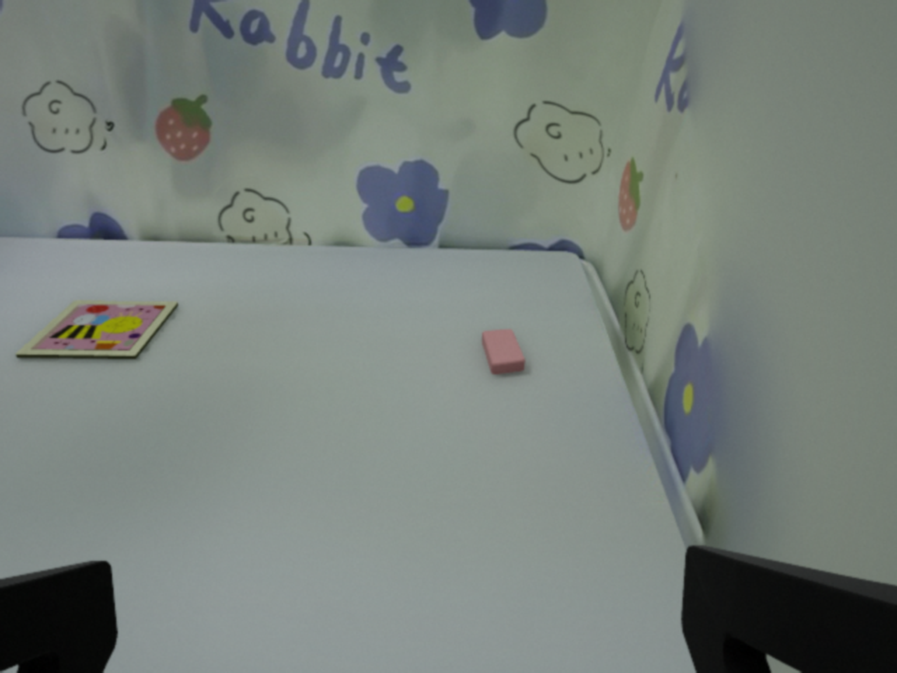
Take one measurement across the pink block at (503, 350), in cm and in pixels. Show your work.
True size ≈ 3.3 cm
Edge pixels: (485, 353), (520, 349)
Apparent size = sqrt((520 - 485)^2 + (353 - 349)^2) = 35 px
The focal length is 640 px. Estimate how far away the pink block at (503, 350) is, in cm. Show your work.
Depth = focal length * true size / apparent size = 640 * 3.3 / 35 = 60.3 cm
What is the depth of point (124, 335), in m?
0.61
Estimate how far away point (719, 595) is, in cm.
8.6
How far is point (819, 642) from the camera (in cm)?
6.5
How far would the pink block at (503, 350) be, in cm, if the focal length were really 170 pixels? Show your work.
Depth = focal length * true size / apparent size = 170 * 3.3 / 35 = 16.0 cm
